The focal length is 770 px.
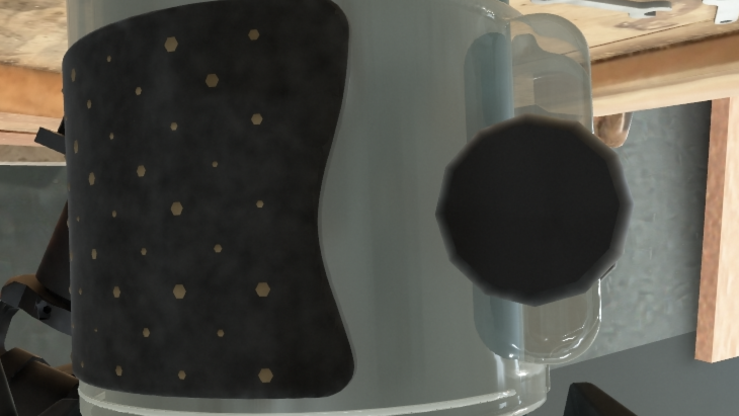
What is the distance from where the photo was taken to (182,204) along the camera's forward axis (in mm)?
84

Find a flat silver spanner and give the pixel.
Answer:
[725, 5]

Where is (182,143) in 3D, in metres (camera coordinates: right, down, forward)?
(-0.021, -0.007, 0.084)

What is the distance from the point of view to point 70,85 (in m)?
0.098

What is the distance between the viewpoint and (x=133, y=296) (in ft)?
0.285

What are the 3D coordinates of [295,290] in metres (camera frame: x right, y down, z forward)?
(-0.008, 0.009, 0.082)

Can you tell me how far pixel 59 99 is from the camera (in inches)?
28.84

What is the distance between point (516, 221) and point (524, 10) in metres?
0.565

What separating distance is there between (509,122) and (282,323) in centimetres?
3.3

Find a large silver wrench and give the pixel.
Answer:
(622, 5)

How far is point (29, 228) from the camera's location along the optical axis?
1494mm

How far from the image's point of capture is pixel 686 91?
31.69 inches

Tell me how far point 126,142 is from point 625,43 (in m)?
0.746

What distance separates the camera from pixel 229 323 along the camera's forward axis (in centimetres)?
8.2

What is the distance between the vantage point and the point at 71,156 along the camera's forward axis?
99 millimetres

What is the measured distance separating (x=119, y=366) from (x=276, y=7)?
45 mm

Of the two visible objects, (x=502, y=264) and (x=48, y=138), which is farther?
(x=48, y=138)

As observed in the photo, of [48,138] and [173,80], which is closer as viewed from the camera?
[173,80]
